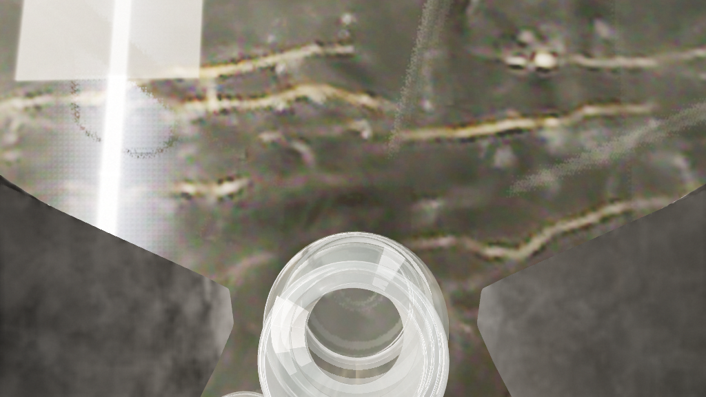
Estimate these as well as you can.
**Question:** I want to know how far the surface at (287, 52) is from the camera.
**Answer:** 0.158 m

**Question:** Nearer to camera: the surface at (265, 124), or the surface at (173, 380)?
**Answer:** the surface at (173, 380)

**Question:** Q: distance between the surface at (287, 52) and the surface at (265, 124)?
**Answer:** 0.030 m

**Question:** What distance separates the surface at (483, 239) from the camera?
**Answer:** 0.146 m

**Question:** How far off is the surface at (12, 93) from whoever took this picture?
**Answer:** 0.158 m

**Question:** Can you estimate how far the surface at (173, 380) is from the surface at (12, 93)?
**Answer:** 0.152 m

